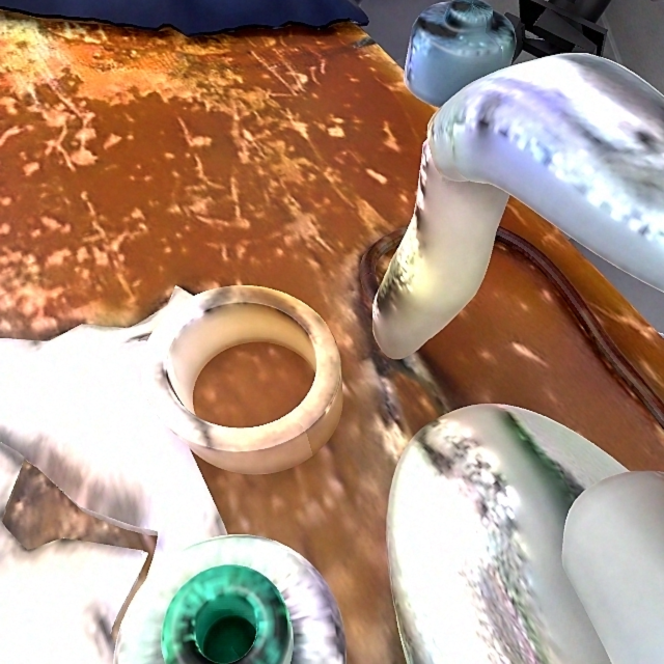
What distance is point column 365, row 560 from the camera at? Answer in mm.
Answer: 253 millimeters
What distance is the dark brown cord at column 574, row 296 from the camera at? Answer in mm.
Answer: 334 millimeters
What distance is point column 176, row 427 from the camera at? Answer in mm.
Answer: 240 millimeters
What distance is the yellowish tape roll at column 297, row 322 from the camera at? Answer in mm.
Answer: 274 millimeters
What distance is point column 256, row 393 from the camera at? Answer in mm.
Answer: 292 millimeters
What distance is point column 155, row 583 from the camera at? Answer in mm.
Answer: 119 millimeters
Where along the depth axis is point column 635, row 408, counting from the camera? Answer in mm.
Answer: 307 millimeters
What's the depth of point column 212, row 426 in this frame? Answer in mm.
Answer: 242 millimeters
